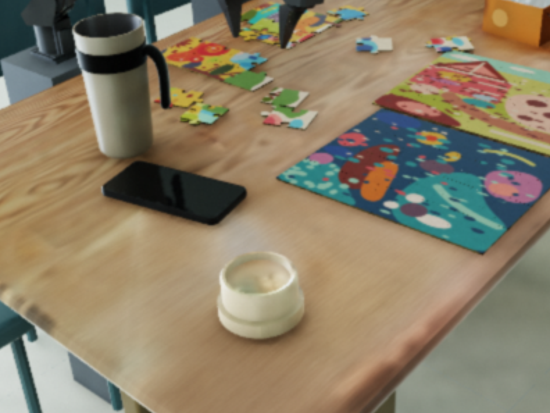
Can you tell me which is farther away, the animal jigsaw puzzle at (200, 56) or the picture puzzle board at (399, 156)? the animal jigsaw puzzle
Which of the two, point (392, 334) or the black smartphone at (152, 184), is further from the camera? the black smartphone at (152, 184)
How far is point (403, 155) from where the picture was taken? about 1130 mm
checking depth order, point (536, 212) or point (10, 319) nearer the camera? point (536, 212)
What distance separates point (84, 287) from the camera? about 935 mm
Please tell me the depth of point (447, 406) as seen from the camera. about 1768 mm
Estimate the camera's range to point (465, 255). about 949 mm
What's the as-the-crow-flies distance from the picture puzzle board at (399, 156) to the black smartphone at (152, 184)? about 316 mm
